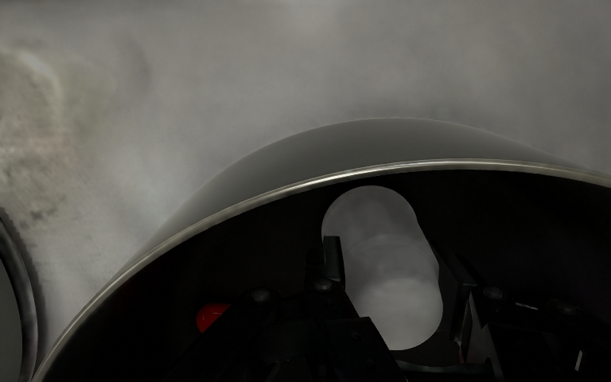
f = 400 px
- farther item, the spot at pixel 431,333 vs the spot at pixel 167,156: spot at pixel 167,156
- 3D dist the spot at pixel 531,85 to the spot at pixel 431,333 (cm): 12.0
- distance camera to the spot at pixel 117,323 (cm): 16.3
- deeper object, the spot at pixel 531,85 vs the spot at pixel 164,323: spot at pixel 164,323
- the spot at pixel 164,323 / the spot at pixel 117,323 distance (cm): 4.6
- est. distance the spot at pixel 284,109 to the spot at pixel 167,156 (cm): 6.0
